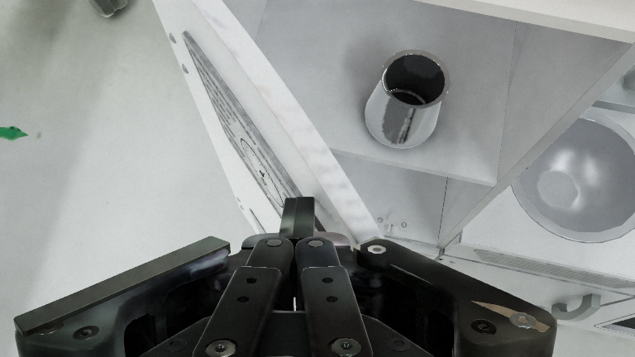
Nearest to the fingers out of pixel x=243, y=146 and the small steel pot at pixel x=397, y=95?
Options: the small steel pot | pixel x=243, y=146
pixel x=243, y=146
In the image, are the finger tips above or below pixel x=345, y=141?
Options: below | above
below
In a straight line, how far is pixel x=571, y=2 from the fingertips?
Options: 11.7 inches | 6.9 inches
6.9 inches
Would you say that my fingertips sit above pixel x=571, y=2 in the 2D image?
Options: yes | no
no
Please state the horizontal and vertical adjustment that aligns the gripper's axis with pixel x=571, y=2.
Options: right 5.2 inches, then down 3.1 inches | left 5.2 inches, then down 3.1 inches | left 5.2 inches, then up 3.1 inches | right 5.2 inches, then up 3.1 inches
right 5.2 inches, then up 3.1 inches
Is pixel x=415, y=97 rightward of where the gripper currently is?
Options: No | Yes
Yes
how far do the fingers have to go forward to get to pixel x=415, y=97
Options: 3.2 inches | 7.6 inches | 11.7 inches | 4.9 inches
11.7 inches
